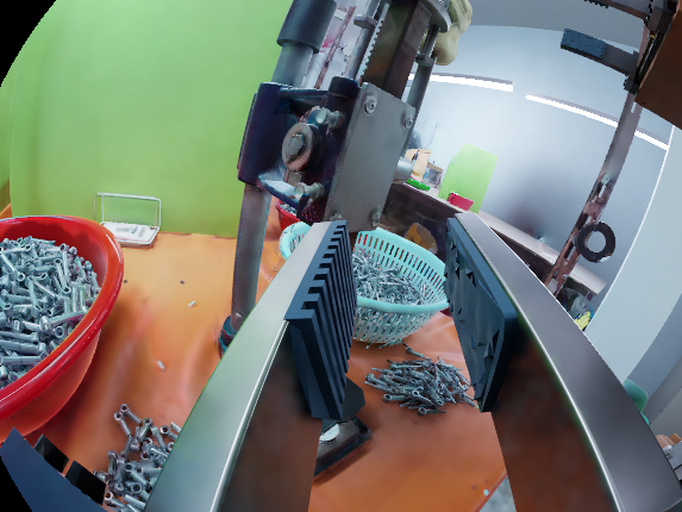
Test item: indicate whether the lever press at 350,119 is located left or right of the gripper.
=> left
In the eye-in-hand camera, how far vertically is the lever press from the gripper's approach line?
=> up by 4 centimeters
How much up or down, in end-effector terms, separates the jaws' aim from the point at 450,484?
=> down by 27 centimeters
Looking down the gripper's axis, how far ahead of the tips is the point at 248,142?
=> 16 centimeters
